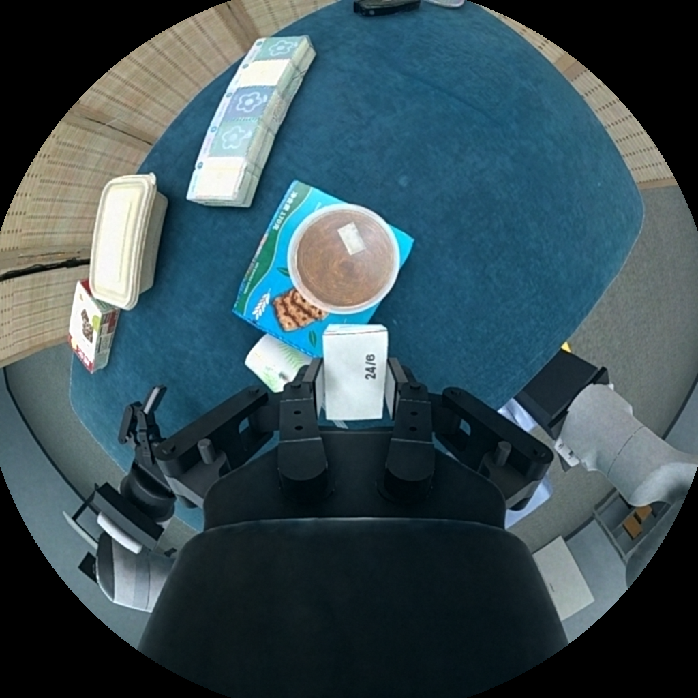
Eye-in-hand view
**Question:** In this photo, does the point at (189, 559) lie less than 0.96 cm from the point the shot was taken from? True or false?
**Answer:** False

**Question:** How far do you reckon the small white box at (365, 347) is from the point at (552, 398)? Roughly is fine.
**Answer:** Just about 46 cm.

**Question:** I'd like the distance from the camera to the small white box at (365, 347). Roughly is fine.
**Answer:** Roughly 14 cm.

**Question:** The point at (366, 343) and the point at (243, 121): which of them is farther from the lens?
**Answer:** It would be the point at (243, 121).

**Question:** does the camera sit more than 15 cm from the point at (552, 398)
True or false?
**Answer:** True

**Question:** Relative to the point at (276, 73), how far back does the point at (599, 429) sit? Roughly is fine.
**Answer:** Roughly 10 cm.

